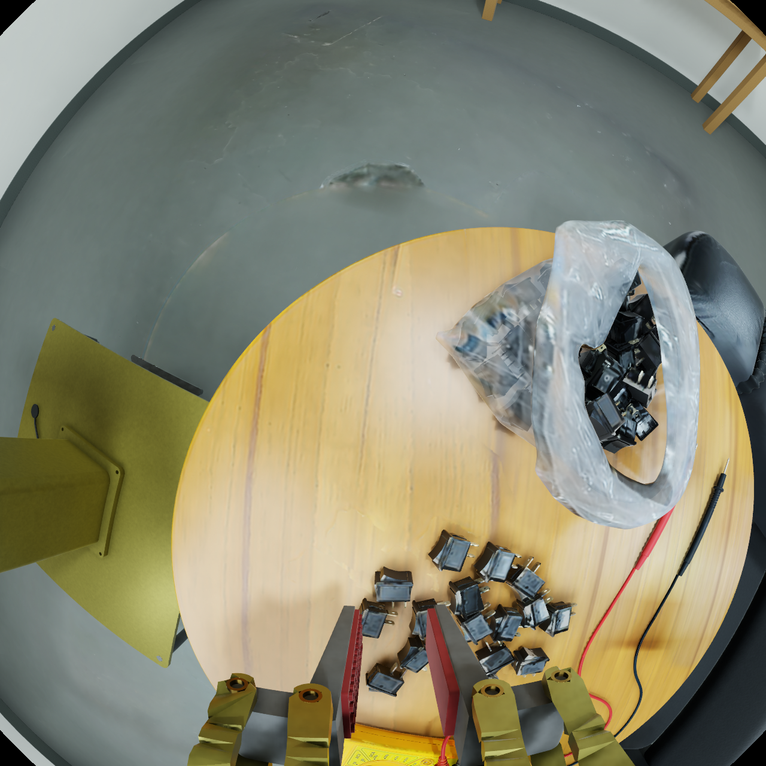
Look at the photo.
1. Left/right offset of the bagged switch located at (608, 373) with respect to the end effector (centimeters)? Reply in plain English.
Measured sideways from the fingers, the position of the bagged switch located at (608, 373) is 11.8 centimeters to the right.
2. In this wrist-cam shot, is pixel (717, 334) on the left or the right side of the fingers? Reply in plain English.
Horizontally, pixel (717, 334) is offset from the gripper to the right.
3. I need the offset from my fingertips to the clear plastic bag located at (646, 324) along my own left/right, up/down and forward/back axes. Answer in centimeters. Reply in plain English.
Reaching the clear plastic bag located at (646, 324) means the fingers travel 16.6 centimeters to the right, 14.8 centimeters up and 4.2 centimeters forward.
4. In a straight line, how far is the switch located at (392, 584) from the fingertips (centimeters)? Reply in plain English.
From the end effector fingertips to the switch located at (392, 584) it is 4.9 centimeters.
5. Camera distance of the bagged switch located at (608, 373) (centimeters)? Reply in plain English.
The bagged switch located at (608, 373) sits 16.7 centimeters from the camera.
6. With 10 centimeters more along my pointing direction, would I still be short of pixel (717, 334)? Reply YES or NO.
NO
